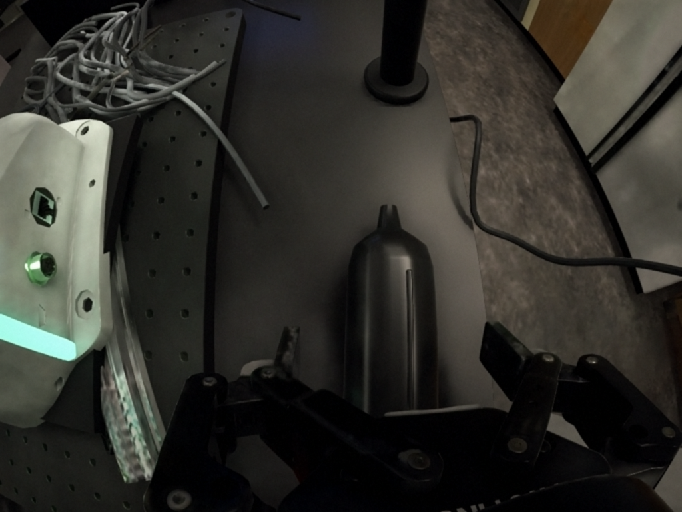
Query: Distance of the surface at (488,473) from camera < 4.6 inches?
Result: Yes
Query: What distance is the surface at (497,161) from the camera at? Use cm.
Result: 120.3 centimeters
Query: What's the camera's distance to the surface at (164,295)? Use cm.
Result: 19.5 centimeters
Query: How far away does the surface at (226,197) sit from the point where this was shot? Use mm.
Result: 230 millimeters
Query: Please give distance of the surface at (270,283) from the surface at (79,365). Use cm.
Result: 12.6 centimeters
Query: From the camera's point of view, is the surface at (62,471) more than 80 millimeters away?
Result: Yes
